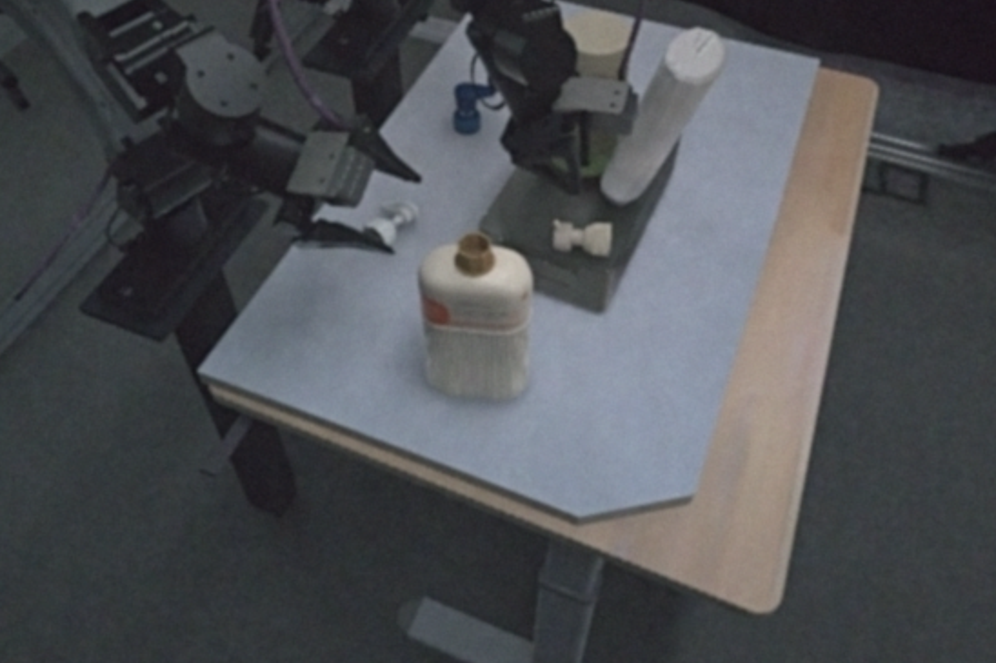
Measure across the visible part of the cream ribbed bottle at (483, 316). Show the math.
Real span ~ 9.7 cm
Edges: (421, 316), (530, 316)
Apparent span = 530 - 421 = 109 px
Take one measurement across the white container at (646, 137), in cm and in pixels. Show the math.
Real span ~ 20.9 cm
Edges: (609, 201), (711, 31)
Apparent span = sqrt((711 - 609)**2 + (201 - 31)**2) = 198 px
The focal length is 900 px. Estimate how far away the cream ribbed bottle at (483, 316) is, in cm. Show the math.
Distance from the camera = focal length * real span / apparent span = 900 * 9.7 / 109 = 80.1 cm
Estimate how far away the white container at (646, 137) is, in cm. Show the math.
Distance from the camera = focal length * real span / apparent span = 900 * 20.9 / 198 = 95.0 cm
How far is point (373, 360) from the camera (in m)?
0.916
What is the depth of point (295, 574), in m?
1.362
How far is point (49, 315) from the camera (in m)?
1.698
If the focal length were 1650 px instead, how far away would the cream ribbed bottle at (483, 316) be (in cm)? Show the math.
Distance from the camera = focal length * real span / apparent span = 1650 * 9.7 / 109 = 146.8 cm
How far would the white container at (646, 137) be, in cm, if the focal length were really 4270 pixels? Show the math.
Distance from the camera = focal length * real span / apparent span = 4270 * 20.9 / 198 = 450.7 cm
